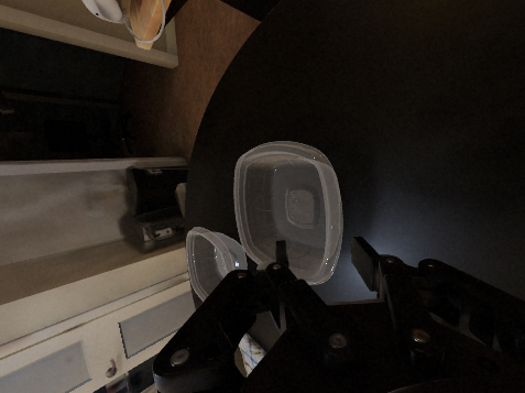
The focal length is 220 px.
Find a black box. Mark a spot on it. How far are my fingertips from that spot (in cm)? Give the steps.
Where the fingertips would meet: pixel (318, 249), depth ≈ 17.1 cm
Black box: pixel (159, 187), depth ≈ 184.0 cm
Forward = object depth − fingertip depth = 184.0 − 17.1 = 166.9 cm
Right of the fingertips ≈ -106.0 cm
Down from the fingertips ≈ -14.9 cm
Straight-line distance = √(forward² + right² + down²) = √(166.9² + (-106.0)² + (-14.9)²) = 198.3 cm
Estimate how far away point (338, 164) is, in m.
0.275
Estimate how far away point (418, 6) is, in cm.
19.6
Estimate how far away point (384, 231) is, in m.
0.251
